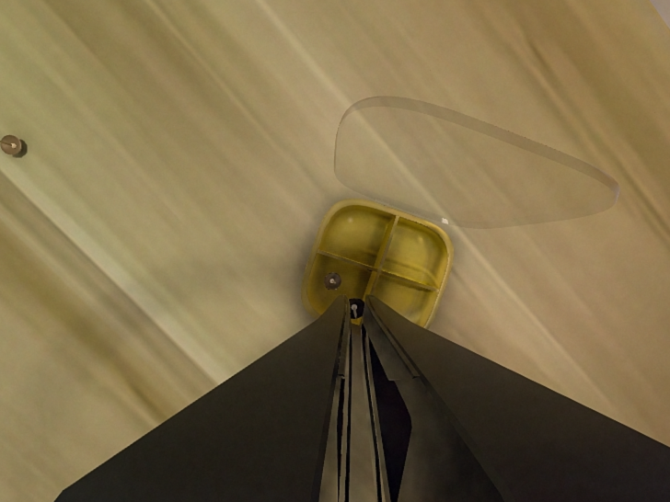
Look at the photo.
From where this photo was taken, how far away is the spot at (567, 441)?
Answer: 20 mm
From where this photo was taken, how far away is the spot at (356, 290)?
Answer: 129 mm
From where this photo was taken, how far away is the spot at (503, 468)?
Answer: 18 mm
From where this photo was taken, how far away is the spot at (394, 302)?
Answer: 129 mm
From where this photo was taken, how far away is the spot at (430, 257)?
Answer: 128 mm
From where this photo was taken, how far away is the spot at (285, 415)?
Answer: 25 mm
